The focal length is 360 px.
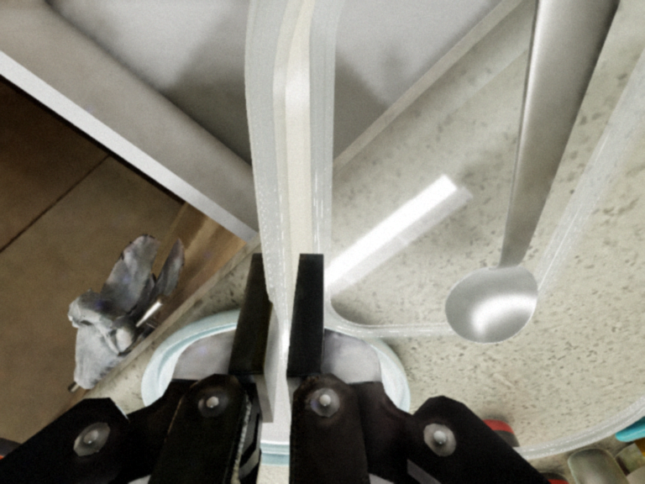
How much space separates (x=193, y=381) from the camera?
71 mm

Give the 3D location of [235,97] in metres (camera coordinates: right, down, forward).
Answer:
(-0.065, -0.108, 0.274)

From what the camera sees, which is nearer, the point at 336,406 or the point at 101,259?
the point at 336,406

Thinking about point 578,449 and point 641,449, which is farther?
point 578,449

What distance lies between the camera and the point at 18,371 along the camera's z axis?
552 mm

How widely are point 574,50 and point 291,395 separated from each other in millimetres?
80

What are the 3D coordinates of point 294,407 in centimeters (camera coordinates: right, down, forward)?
(-0.5, 2.8, 6.2)

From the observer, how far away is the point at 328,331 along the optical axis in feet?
0.267

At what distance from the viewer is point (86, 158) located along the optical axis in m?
0.899

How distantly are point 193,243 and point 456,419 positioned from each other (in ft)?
1.837

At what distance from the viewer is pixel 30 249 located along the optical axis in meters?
0.672

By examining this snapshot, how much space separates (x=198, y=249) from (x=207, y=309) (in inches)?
12.09

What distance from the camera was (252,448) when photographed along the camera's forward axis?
71 mm

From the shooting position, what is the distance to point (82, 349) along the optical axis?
37.7cm

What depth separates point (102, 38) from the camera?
0.249 m

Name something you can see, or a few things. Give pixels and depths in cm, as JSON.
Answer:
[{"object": "spoon", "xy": [579, 26], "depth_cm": 5.7}]

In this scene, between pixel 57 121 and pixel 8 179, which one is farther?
pixel 57 121

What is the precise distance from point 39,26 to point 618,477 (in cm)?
54.2
